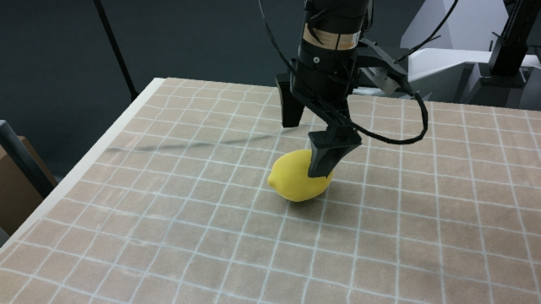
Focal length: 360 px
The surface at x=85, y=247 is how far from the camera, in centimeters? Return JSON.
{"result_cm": 46.9}
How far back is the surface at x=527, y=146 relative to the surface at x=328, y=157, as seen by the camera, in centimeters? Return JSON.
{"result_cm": 13.5}
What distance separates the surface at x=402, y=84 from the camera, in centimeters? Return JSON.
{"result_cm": 37.9}
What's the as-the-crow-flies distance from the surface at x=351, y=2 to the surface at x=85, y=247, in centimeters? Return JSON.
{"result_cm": 42.8}
